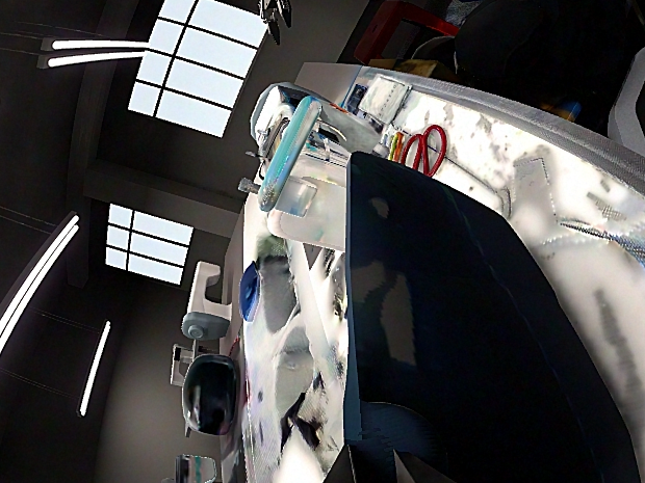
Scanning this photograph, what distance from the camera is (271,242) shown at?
53.34 inches

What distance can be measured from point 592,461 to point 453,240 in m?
0.138

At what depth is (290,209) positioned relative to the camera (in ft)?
0.932

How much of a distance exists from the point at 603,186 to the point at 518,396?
0.750 ft

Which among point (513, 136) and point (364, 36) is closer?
point (513, 136)

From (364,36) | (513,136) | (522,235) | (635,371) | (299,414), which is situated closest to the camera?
(635,371)

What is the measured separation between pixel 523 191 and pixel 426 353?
26.9 cm

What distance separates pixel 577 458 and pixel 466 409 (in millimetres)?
57

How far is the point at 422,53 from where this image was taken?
4.023ft

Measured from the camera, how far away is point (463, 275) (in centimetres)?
14.9

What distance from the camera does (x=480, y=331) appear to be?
114 millimetres

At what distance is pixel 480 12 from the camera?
0.721 metres

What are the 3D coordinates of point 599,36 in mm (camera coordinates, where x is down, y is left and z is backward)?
(-501, -670, -441)

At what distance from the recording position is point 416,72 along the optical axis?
898 millimetres

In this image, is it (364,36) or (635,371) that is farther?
(364,36)

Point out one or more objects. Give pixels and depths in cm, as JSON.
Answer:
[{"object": "red handled scissors", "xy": [421, 140], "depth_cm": 45.2}]

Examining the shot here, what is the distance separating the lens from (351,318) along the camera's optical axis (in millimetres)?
106

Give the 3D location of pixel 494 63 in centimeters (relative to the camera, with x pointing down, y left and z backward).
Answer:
(-46.5, -44.6, -65.3)
